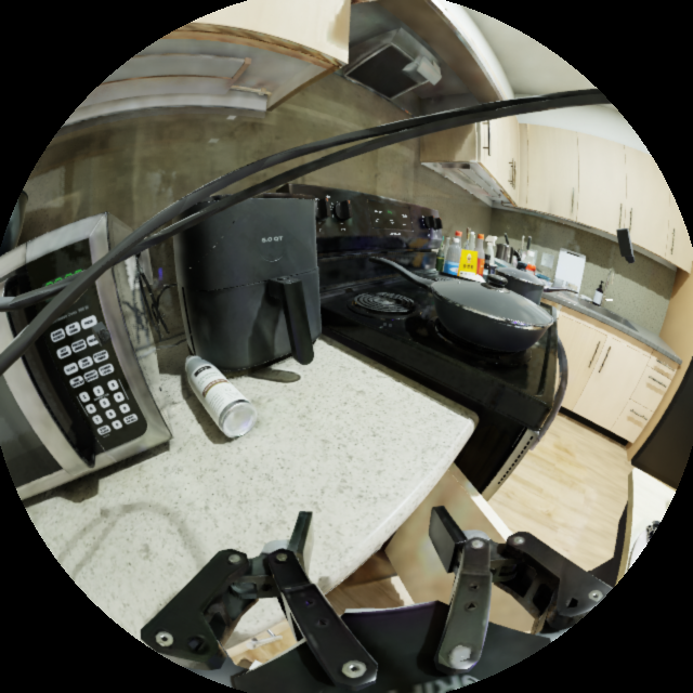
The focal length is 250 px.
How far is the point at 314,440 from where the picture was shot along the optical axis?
29.0cm

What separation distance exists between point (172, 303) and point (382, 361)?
506 mm

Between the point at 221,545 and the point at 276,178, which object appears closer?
the point at 276,178

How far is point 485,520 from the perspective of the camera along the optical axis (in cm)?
27.5

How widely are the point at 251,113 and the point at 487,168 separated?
3.208 ft

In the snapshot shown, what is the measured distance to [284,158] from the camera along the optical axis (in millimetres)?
77

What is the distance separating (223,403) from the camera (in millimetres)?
265

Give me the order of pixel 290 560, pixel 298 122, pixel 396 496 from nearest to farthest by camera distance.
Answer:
1. pixel 290 560
2. pixel 396 496
3. pixel 298 122

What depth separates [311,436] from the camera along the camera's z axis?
0.294m

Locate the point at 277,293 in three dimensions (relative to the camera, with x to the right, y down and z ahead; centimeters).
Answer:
(-10.1, -7.8, 35.1)

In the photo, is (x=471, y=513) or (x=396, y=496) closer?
(x=396, y=496)

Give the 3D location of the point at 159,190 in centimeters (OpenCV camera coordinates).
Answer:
(-41.3, -34.6, 36.0)

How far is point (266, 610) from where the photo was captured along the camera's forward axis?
0.110 metres

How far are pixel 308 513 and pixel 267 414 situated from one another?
23.3cm

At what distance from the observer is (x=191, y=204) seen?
0.066 meters

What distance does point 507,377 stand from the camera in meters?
0.328

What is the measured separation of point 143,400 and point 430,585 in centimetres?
75.5
